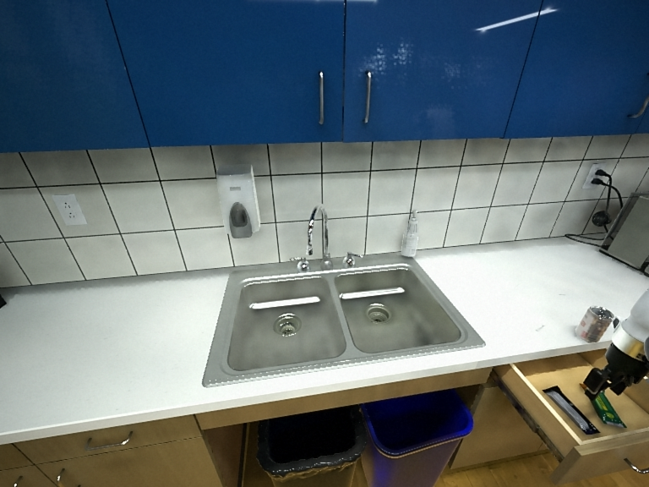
**Work out how long the drink can at x=592, y=320 is.**
11.4 centimetres

**Camera-to-faucet spout range?**
107.8 centimetres

**Give me the range from the camera to the black snack bar at x=564, y=405.**
80.6 centimetres

